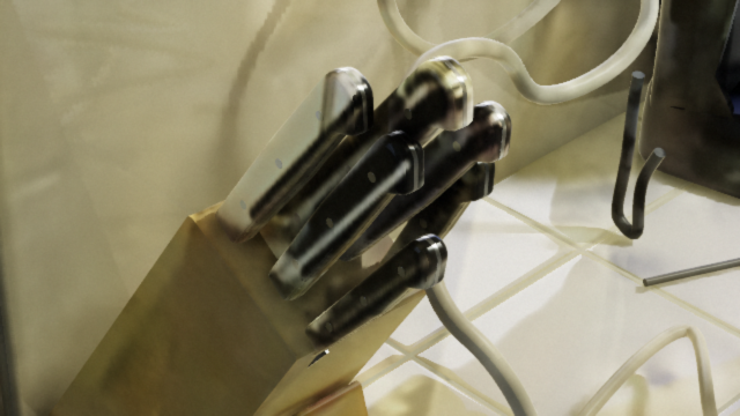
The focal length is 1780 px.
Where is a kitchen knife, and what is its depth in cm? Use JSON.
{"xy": [331, 220], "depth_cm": 72.7}
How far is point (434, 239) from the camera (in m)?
0.697
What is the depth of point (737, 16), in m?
1.131
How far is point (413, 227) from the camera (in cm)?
77.3
